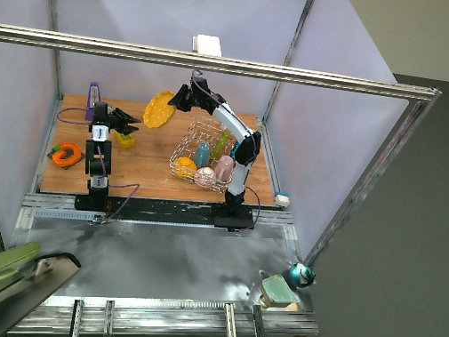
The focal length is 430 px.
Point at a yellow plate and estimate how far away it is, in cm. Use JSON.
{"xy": [158, 116], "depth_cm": 195.2}
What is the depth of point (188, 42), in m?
2.217
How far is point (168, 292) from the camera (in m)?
1.699
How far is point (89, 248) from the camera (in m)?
1.751
